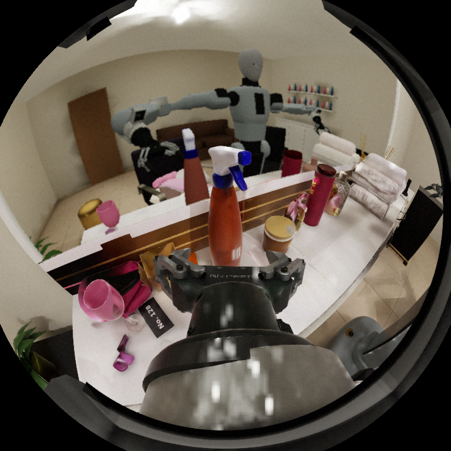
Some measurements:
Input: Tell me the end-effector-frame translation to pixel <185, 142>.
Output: left: 7.2 centimeters; up: 16.5 centimeters; forward: 5.3 centimeters
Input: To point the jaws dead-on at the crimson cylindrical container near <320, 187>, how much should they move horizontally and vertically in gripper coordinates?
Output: right: 25.4 centimeters; up: 10.3 centimeters
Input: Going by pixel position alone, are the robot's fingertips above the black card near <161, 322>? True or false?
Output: true
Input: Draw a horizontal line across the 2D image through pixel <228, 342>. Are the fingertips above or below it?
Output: above
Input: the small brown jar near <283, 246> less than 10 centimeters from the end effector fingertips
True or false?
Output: false
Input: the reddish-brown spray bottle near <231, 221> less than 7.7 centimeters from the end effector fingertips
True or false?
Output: true
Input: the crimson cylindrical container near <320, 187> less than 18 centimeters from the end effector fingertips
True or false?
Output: false
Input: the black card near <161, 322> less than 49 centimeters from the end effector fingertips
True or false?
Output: true
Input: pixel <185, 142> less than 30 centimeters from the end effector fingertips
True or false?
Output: true
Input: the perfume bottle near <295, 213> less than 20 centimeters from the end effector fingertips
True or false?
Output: false
